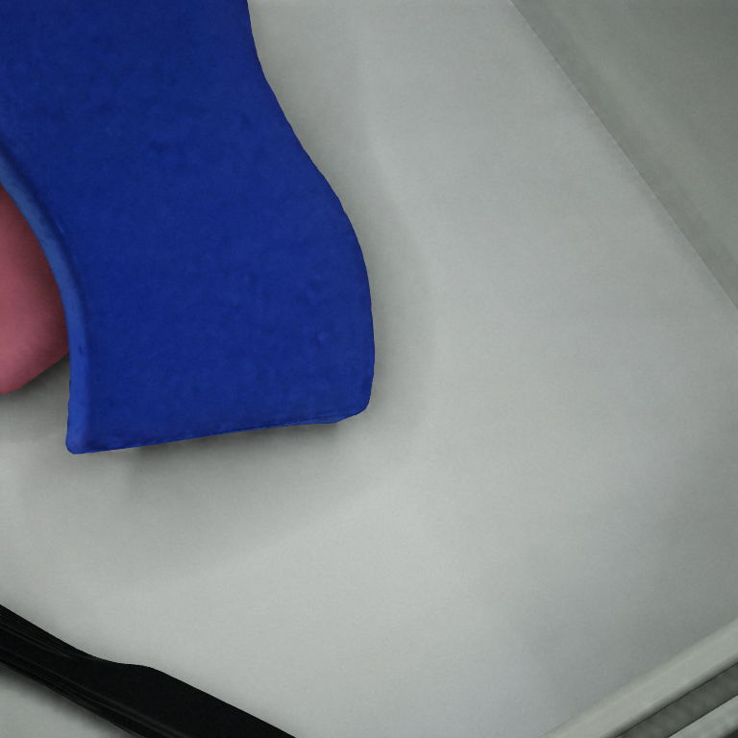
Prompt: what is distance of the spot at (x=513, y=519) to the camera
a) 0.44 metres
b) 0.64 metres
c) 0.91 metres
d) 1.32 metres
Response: b

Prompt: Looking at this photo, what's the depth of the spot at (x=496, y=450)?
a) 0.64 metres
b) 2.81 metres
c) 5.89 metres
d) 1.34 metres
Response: a

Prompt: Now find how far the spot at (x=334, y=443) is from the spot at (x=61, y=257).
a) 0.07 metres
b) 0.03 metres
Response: a

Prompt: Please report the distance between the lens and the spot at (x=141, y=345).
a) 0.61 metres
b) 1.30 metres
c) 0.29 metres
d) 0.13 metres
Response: a

